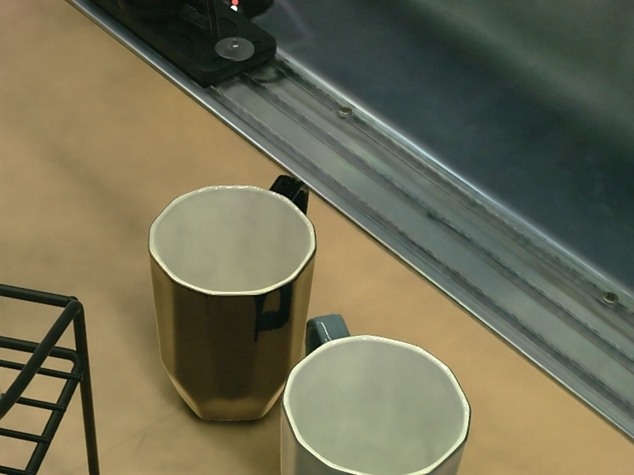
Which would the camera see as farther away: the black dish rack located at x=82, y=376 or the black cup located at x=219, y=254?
The black cup.
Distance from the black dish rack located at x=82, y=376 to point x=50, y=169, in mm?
349 mm.
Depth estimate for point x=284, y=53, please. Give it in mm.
970 mm.
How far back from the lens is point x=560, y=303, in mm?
785 mm.
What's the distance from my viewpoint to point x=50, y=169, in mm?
851 mm.
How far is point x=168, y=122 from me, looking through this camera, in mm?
897 mm.
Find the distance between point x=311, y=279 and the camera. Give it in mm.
648 mm.
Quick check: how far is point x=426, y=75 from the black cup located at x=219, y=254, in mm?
323 mm.
